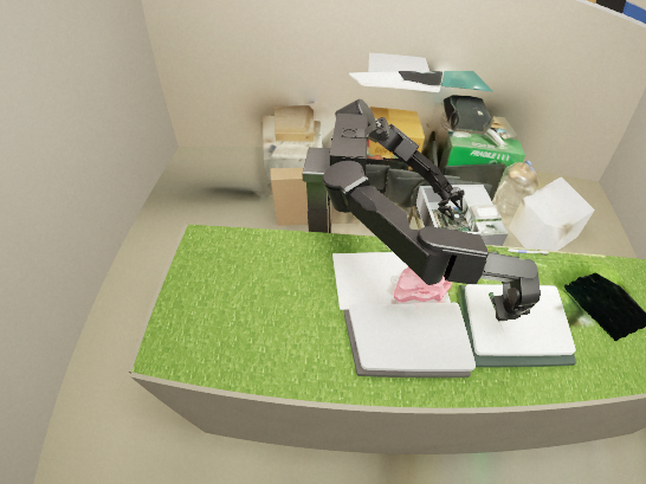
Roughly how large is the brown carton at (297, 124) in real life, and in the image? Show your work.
True size: about 26.1 cm
Edge pixels: (274, 124), (313, 124)
Size in pixels = 313 - 274 = 39 px
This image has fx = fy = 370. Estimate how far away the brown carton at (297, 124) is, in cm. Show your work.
Depth = focal length * true size / size in pixels = 370 * 26.1 / 39 = 247.6 cm
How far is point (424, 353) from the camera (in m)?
1.001
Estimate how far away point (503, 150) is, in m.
2.310
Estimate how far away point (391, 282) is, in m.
1.185
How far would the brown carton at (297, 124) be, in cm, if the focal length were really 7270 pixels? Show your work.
Depth = focal length * true size / size in pixels = 7270 * 26.1 / 39 = 4865.3 cm
